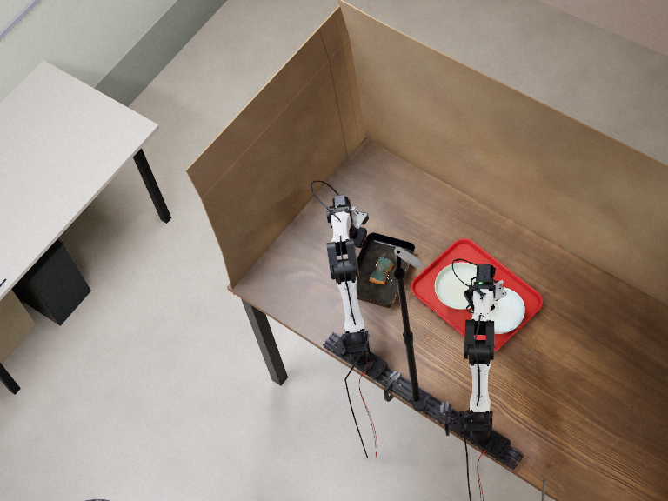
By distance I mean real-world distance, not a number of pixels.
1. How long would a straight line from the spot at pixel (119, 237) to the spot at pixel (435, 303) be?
As the crow flies, the spot at pixel (119, 237) to the spot at pixel (435, 303) is 181 cm.
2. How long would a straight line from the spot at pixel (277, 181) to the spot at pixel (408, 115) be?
As the crow flies, the spot at pixel (277, 181) to the spot at pixel (408, 115) is 53 cm.
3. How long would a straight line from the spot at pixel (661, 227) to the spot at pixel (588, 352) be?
As the crow flies, the spot at pixel (661, 227) to the spot at pixel (588, 352) is 54 cm.
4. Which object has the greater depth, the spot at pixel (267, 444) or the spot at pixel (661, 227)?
Between the spot at pixel (267, 444) and the spot at pixel (661, 227), the one lying at greater depth is the spot at pixel (267, 444).
